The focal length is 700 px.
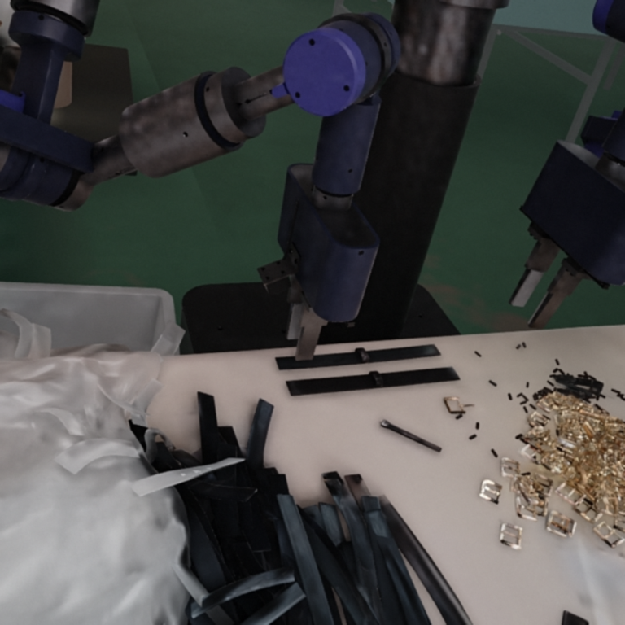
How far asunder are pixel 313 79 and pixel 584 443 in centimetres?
47.4

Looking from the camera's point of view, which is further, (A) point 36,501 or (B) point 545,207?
(B) point 545,207

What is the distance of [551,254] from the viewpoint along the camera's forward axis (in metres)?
0.780

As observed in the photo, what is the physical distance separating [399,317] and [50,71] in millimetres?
721

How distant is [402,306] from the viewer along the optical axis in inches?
47.32

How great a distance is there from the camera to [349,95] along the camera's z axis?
50.2 cm

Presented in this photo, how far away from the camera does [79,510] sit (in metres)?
0.474

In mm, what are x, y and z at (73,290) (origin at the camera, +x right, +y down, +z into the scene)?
(-487, -44, 1427)

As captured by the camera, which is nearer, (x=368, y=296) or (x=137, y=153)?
(x=137, y=153)

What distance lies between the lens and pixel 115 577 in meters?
0.462

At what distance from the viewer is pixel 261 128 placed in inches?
24.41

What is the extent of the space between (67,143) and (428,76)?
0.514 metres

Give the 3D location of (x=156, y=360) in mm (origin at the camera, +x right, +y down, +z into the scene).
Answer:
(-164, 50, 736)

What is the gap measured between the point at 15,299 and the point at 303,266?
0.946 m

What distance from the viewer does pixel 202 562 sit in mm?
496

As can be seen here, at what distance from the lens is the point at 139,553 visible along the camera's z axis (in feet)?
1.588

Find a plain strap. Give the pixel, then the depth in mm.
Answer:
(360,564), 572 mm

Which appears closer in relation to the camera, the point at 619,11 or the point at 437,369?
the point at 619,11

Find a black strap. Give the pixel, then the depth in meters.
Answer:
[332, 386], 0.746 meters
